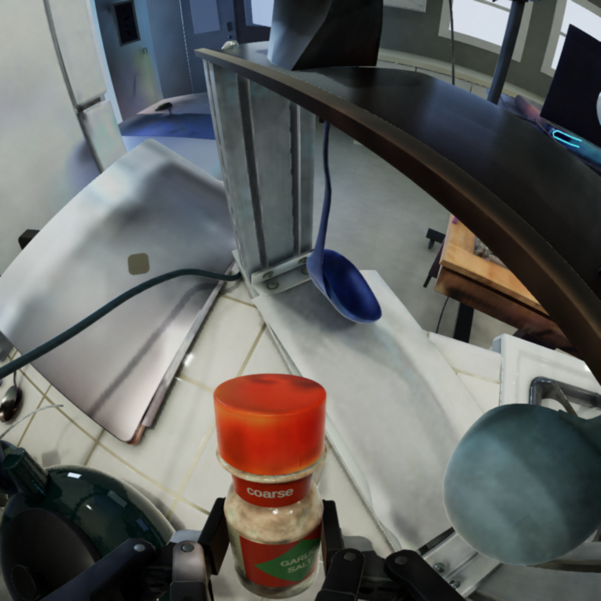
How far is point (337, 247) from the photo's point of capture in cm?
173.0

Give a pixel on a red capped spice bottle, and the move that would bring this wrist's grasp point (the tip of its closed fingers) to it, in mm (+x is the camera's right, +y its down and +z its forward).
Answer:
(270, 536), offset (1, -16, -35)

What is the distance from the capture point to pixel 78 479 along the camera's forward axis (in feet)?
0.545

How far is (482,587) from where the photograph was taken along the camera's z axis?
0.379 ft

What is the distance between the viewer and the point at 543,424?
0.067m

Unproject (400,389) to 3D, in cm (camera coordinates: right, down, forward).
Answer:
(8.3, 7.4, 23.8)

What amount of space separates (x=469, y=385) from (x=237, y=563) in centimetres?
28.7

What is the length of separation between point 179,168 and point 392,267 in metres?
1.412

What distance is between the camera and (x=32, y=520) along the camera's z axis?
4.69 inches

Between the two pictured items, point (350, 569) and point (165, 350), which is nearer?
point (350, 569)

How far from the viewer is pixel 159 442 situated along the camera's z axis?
0.846 ft

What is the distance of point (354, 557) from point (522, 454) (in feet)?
0.223

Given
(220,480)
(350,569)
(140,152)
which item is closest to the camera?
(350,569)

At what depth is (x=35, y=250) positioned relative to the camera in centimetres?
26.4

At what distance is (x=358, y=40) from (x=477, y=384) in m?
0.331

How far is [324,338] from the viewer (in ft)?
0.886

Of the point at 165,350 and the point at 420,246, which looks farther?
the point at 420,246

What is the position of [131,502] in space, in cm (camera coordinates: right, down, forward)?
(-12.7, 15.2, 17.0)
